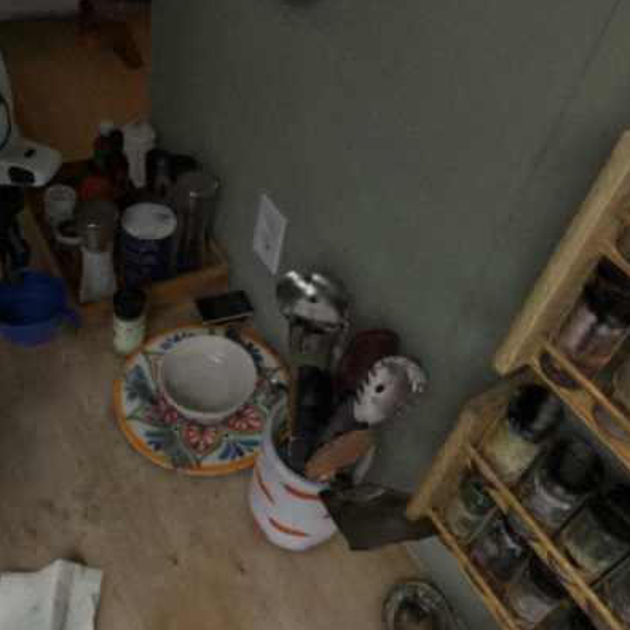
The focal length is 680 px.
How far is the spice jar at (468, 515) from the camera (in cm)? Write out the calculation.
True size ~ 5.0 cm
Endpoints: (446, 493), (481, 527)
Size in pixels = sqrt((481 - 446)**2 + (527 - 493)**2) = 49 px
Depth = focal length * true size / size in pixels = 680 * 5.0 / 49 = 69.4 cm
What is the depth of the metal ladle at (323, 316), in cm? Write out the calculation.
True size ~ 6.2 cm
Endpoints: (304, 331), (345, 301)
Size in pixels = sqrt((345 - 304)**2 + (331 - 301)**2) = 51 px
Depth = focal length * true size / size in pixels = 680 * 6.2 / 51 = 82.7 cm
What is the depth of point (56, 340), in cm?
106.3
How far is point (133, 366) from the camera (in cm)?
103.8
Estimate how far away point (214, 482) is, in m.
0.947
